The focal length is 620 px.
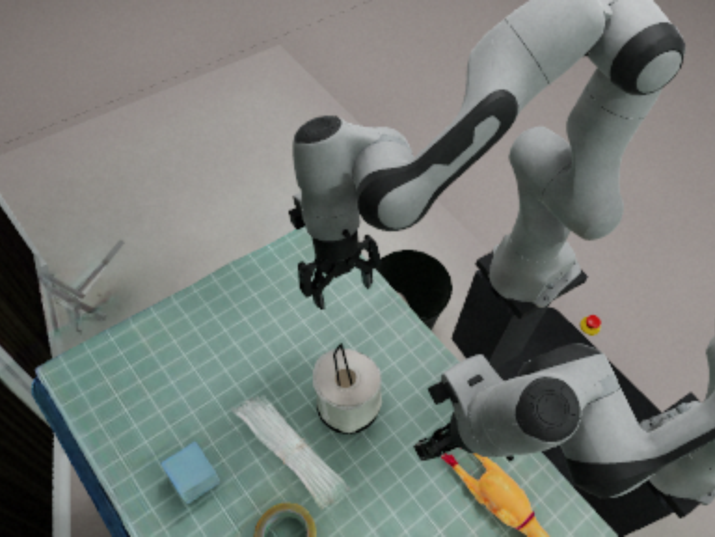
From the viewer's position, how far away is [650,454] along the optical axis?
681mm

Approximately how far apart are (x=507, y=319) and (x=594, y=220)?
0.410 m

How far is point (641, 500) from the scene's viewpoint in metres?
1.227

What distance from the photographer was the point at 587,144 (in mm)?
1013

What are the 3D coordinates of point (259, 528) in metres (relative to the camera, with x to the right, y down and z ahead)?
(-0.166, 0.446, 1.080)

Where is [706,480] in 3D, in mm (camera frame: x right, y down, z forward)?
(636, 386, 1087)

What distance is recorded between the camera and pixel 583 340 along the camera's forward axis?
1975 millimetres

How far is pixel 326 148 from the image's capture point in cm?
86.6

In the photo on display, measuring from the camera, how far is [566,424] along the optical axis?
0.650 meters

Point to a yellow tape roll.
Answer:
[278,513]

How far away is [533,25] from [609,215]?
1.329 feet

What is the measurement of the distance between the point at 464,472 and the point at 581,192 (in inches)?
22.09

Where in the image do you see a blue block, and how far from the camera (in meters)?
(188, 472), 1.107 meters

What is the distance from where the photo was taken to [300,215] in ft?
3.373

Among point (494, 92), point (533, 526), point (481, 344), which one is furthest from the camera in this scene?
point (481, 344)

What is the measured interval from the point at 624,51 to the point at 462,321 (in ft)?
3.052

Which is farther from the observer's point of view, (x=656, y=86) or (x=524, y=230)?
(x=524, y=230)

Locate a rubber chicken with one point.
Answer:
(496, 495)

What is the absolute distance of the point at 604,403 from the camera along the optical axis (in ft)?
2.300

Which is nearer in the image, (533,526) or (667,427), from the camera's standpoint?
(667,427)
